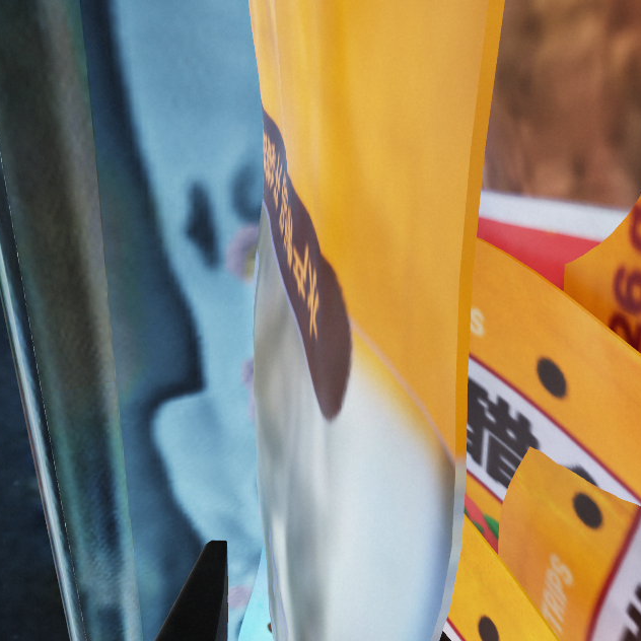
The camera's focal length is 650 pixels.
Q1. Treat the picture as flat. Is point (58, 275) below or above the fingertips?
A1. above

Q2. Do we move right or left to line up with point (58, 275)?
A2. left

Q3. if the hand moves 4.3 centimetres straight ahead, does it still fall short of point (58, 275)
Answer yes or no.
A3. yes

